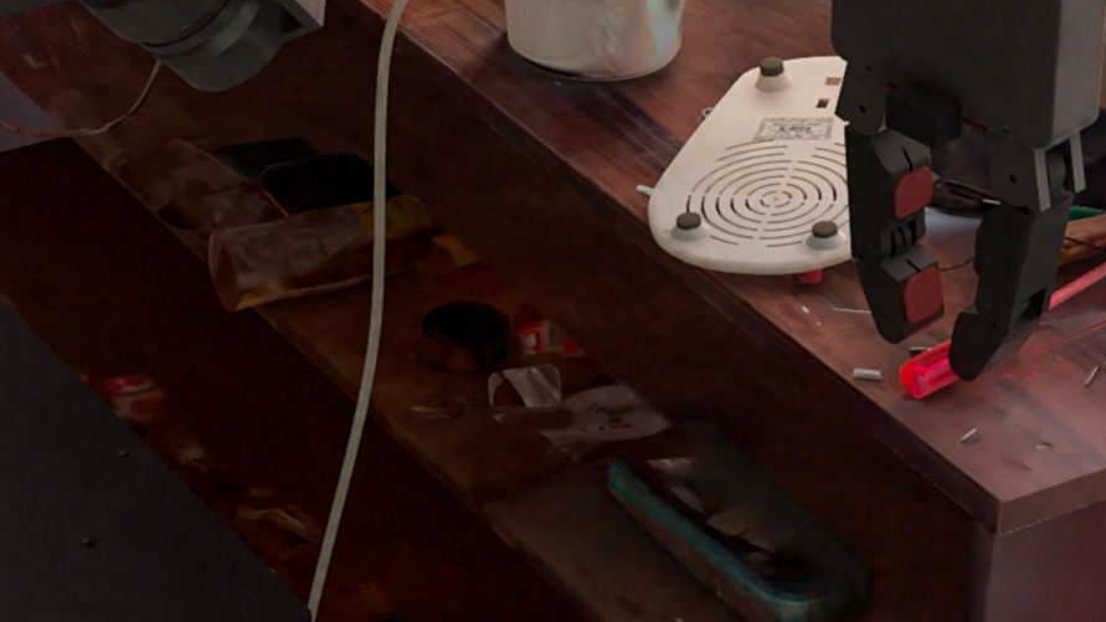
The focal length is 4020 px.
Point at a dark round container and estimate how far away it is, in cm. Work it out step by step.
Position in the image: (454, 334)
Edges: (422, 335), (511, 335)
Size in the image = 511 − 422 = 89 px
Real size ≈ 7.0 cm
Depth = focal length × real size ÷ size in the image = 4020 × 7.0 ÷ 89 = 316.2 cm
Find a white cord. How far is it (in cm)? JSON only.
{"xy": [377, 227], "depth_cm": 300.2}
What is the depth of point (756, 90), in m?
2.81
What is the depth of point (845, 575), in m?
2.90
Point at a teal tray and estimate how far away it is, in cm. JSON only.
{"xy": [690, 503], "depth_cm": 296.9}
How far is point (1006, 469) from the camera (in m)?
2.45
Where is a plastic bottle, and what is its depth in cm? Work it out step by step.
Position in the image: (335, 246)
Edges: (288, 216), (304, 295)
Size in the image = √((304 − 288)² + (295 − 216)²) = 81 px
Real size ≈ 6.5 cm
Depth = focal length × real size ÷ size in the image = 4020 × 6.5 ÷ 81 = 322.6 cm
